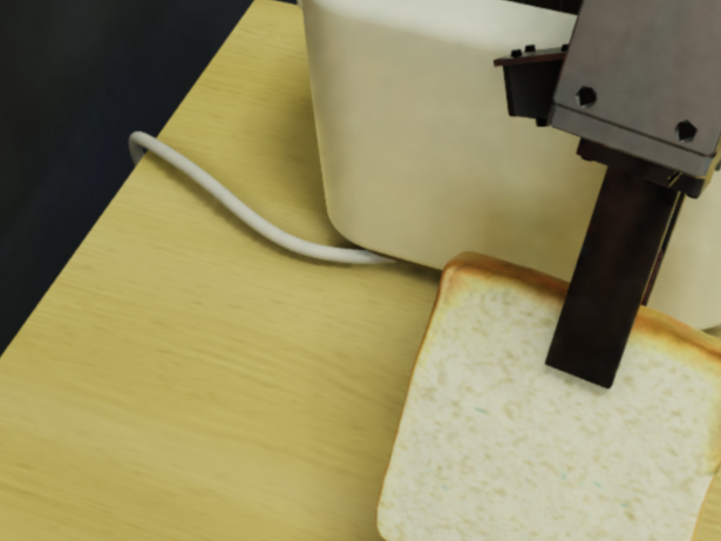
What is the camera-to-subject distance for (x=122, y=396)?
661 millimetres

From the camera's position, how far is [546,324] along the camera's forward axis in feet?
1.41

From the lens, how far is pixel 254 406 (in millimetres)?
648

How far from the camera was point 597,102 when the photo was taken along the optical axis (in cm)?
33.9

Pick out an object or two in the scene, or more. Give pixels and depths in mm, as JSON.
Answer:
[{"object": "bread slice", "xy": [628, 506], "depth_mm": 435}]

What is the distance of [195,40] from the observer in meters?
0.90

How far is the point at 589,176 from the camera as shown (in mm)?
581

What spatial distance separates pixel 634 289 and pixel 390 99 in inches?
8.56

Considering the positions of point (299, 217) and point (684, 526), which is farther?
point (299, 217)

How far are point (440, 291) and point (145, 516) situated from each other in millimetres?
238

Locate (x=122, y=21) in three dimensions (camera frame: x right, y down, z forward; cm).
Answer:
(-13.8, -14.4, 79.8)

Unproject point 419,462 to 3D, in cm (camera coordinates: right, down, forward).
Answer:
(2.0, 6.6, 46.0)

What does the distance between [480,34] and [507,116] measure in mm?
40

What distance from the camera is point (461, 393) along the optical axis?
1.469 feet

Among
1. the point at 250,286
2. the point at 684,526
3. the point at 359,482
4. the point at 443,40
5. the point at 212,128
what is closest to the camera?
the point at 684,526

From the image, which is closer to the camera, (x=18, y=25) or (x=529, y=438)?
(x=529, y=438)

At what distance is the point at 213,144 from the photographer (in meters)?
0.77

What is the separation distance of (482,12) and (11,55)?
0.873 feet
